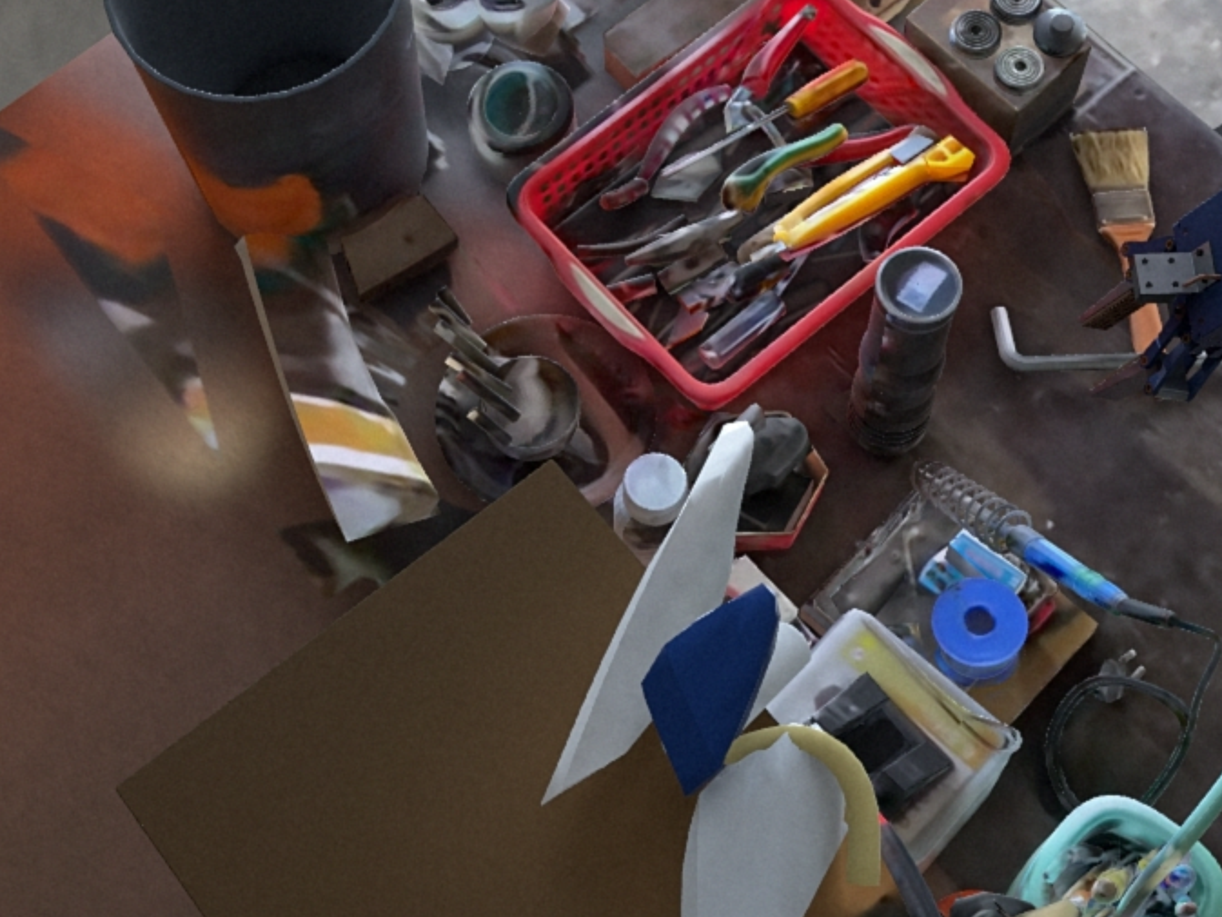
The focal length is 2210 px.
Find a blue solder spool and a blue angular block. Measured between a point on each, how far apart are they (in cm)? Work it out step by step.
Blue solder spool: at (988, 616), depth ≈ 134.7 cm
Blue angular block: at (729, 678), depth ≈ 104.7 cm
Difference in the image plane ≈ 19.0 cm
Depth difference = 134.7 − 104.7 = 30.0 cm
Distance = √(difference in the image plane² + depth difference²) = √(19.0² + 30.0²) = 35.5 cm
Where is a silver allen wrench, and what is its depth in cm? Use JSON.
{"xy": [1012, 358], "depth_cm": 145.8}
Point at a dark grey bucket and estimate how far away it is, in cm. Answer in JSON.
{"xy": [307, 137], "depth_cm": 138.6}
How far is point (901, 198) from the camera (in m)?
1.477
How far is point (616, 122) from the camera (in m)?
1.509
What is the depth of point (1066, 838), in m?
1.240
